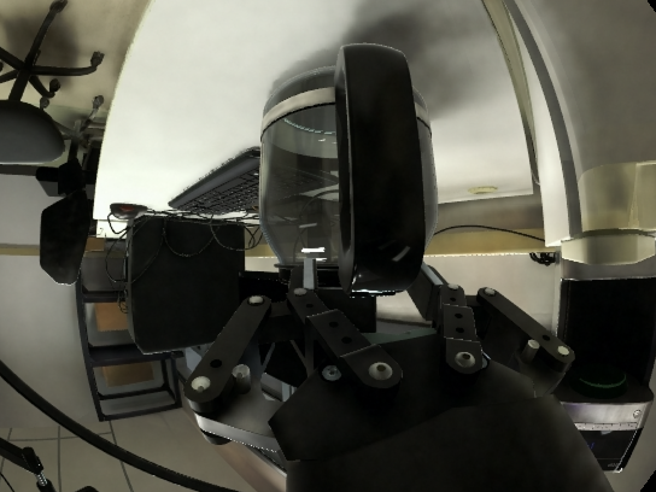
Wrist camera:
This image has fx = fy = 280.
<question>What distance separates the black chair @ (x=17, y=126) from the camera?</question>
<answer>39.7 cm</answer>
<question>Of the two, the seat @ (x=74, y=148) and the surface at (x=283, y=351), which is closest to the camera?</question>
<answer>the surface at (x=283, y=351)</answer>
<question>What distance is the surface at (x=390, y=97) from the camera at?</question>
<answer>10.9 cm</answer>
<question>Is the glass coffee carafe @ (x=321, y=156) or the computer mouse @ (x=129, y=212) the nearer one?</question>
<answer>the glass coffee carafe</answer>
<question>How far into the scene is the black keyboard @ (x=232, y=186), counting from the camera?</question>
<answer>44.5 cm</answer>
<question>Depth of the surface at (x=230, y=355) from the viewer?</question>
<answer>8.1 cm</answer>
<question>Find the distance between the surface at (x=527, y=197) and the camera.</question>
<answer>59.8 cm</answer>
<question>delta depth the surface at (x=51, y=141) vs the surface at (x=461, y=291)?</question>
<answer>45.0 cm</answer>
